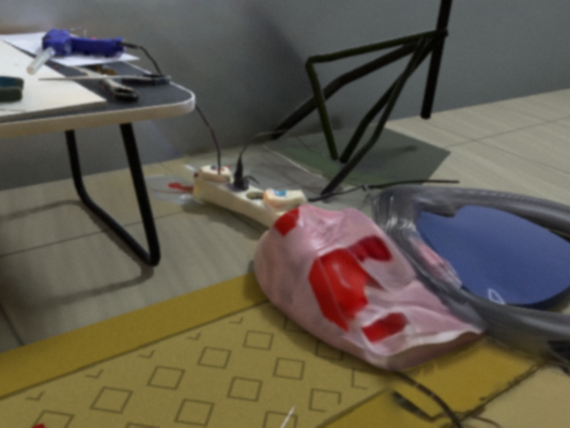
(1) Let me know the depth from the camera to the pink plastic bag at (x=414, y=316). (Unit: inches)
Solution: The depth is 27.8 inches.
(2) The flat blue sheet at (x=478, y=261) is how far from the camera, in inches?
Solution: The depth is 33.4 inches.
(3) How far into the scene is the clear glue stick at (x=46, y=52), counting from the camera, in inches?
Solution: It's about 31.3 inches away.
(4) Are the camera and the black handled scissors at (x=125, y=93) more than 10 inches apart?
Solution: Yes.
